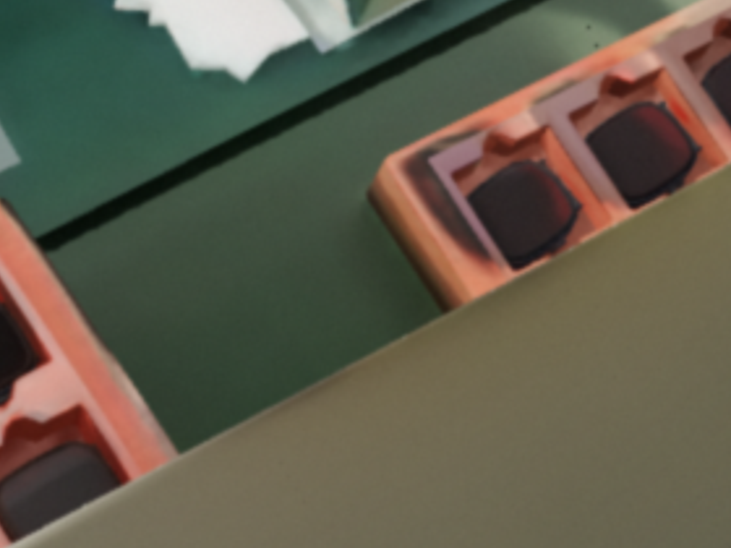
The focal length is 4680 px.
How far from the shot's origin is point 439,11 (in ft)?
6.99

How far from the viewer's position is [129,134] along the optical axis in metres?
2.07

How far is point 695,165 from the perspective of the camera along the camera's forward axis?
2127mm

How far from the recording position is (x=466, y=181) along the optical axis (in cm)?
209.3

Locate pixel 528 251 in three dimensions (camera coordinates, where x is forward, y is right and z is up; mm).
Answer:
(2072, 72, 10)

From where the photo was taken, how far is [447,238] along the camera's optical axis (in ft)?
6.75

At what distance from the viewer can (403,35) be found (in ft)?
6.96

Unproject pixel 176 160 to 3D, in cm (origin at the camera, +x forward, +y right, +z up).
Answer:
(206.8, -8.4, 5.0)

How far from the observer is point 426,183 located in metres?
2.06

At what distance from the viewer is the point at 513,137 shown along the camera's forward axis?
2.09m

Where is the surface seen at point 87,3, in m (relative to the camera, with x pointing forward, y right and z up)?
(2.093, -0.124, 0.121)

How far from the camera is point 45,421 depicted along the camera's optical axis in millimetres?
1848
